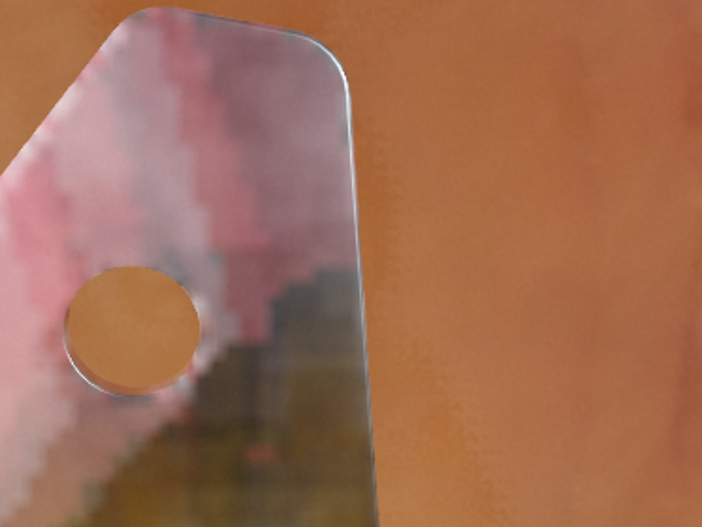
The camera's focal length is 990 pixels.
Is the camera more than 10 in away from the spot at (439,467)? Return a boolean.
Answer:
false
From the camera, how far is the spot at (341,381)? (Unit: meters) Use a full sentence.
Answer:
From the viewpoint of this photo, the spot at (341,381) is 0.070 m away.
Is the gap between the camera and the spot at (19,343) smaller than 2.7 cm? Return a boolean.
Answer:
false
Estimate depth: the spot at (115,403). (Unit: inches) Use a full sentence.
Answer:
The camera is separated from the spot at (115,403) by 2.7 in.
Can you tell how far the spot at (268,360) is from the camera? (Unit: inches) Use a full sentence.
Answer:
From the lens, the spot at (268,360) is about 2.7 in away.
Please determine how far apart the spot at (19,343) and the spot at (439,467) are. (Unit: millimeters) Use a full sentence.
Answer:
The 3D distance between the spot at (19,343) and the spot at (439,467) comes to 123 mm.
